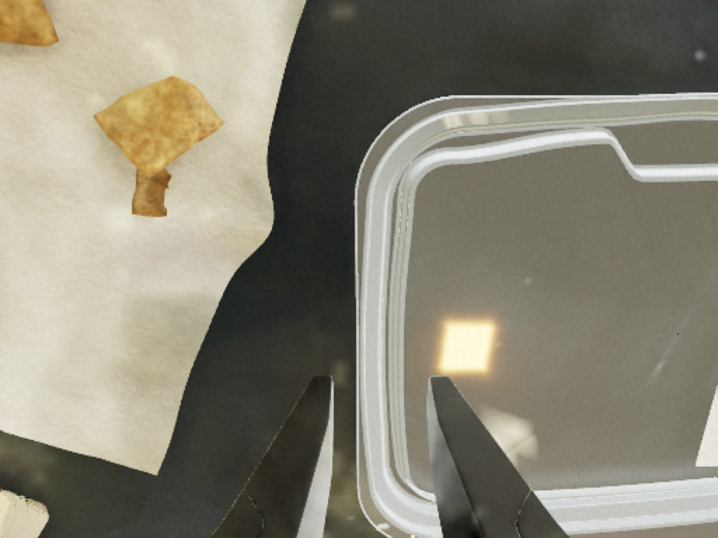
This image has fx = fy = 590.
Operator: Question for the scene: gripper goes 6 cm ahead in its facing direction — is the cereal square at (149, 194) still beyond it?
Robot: no
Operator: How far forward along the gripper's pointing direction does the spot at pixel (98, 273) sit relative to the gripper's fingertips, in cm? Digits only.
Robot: 2.0
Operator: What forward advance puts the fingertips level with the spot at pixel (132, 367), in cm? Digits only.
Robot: 1.3
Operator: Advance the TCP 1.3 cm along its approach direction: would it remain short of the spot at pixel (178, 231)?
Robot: yes
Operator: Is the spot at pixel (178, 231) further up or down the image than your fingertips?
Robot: up
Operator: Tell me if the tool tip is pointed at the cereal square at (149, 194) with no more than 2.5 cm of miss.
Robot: no
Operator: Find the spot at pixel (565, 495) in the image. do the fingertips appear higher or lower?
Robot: higher
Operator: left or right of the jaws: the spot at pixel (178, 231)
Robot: left
